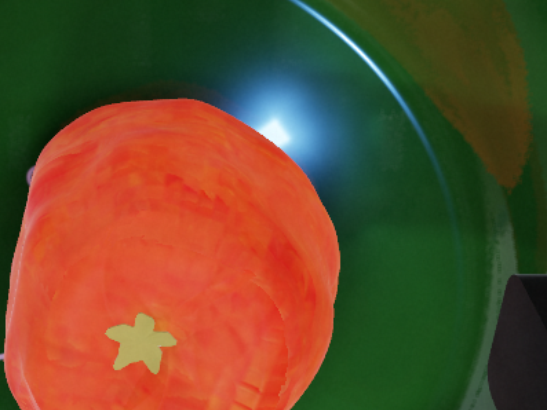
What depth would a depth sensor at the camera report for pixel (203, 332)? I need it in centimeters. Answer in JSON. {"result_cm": 13.1}
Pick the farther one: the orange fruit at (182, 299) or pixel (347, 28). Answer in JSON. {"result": "pixel (347, 28)"}
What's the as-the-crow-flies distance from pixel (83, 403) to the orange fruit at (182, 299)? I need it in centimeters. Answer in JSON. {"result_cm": 2.4}
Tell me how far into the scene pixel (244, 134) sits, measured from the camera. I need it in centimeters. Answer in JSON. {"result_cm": 16.0}
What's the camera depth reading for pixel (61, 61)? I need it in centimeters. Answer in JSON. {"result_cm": 16.6}
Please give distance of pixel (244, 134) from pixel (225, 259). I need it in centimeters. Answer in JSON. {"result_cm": 3.9}
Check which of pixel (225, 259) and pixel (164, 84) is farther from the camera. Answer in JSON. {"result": "pixel (164, 84)"}
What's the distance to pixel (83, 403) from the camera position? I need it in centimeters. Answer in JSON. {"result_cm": 13.2}
